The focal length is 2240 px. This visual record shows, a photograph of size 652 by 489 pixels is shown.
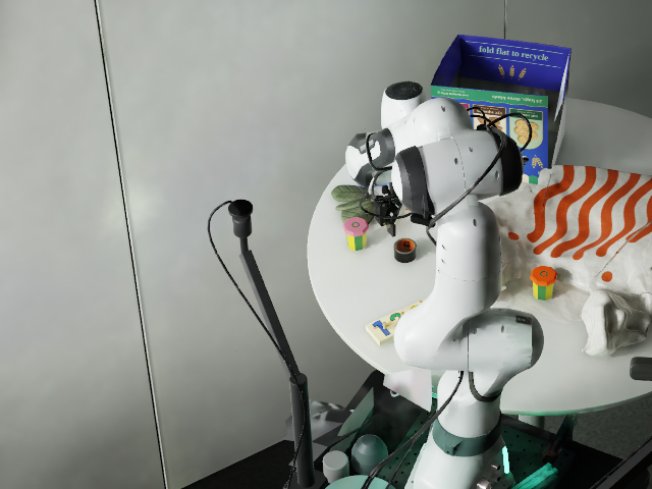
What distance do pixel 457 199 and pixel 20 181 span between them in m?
1.307

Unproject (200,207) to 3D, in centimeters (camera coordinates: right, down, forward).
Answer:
(-27.6, -8.2, 491.4)

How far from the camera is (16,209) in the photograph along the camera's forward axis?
4632mm

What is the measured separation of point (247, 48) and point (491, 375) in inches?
45.60

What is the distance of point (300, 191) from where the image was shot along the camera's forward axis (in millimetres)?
5053

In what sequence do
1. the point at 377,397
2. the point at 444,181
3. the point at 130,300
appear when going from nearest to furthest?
the point at 444,181, the point at 377,397, the point at 130,300

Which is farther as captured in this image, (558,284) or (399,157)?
(558,284)

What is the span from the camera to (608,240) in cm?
439.3

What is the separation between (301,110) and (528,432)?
1019 mm

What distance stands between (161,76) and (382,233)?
0.567 metres

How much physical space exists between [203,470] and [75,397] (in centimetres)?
51.8

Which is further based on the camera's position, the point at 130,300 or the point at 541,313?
the point at 130,300

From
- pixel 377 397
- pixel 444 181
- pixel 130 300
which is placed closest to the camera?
pixel 444 181

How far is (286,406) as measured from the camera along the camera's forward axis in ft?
18.003

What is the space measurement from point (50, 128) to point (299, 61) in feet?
1.926

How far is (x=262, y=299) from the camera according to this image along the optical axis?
3.996 m

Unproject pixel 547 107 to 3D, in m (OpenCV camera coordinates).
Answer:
(0.444, -0.274, 4.483)

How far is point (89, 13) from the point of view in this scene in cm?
442.6

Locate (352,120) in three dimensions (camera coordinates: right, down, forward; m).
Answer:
(0.060, -0.277, 5.008)

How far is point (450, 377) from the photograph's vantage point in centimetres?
394.0

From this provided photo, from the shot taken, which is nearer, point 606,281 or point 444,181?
point 444,181

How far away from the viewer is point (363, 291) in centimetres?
441.1

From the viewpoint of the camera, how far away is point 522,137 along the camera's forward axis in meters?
4.546
